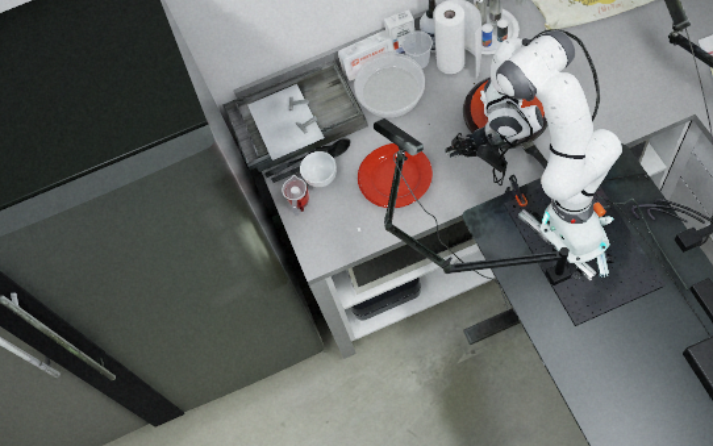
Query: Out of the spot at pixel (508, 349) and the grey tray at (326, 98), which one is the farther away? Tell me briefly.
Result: the spot at pixel (508, 349)
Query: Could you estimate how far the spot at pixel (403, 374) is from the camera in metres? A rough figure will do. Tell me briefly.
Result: The spot at pixel (403, 374) sits about 3.5 metres away.
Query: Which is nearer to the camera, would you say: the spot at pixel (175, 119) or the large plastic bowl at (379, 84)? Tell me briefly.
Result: That's the spot at pixel (175, 119).
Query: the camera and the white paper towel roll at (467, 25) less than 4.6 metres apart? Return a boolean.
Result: true
